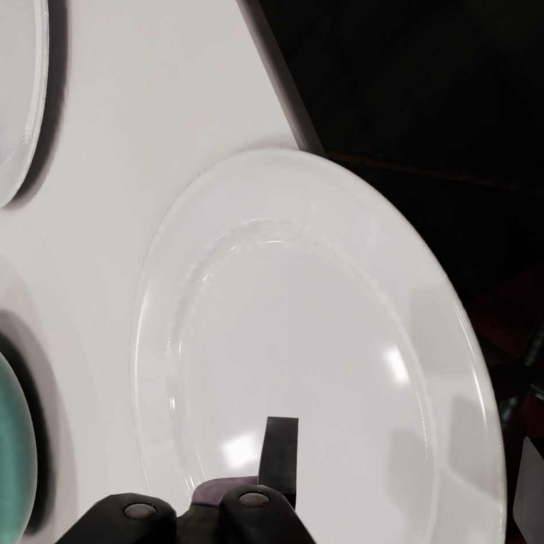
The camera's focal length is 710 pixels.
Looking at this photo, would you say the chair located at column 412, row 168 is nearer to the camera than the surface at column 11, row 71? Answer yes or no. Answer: no
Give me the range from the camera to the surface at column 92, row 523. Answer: 4.3 inches
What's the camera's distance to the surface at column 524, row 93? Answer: 37.6 inches
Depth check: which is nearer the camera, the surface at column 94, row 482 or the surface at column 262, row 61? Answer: the surface at column 262, row 61
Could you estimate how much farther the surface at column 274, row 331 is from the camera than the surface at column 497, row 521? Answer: 3.0 inches
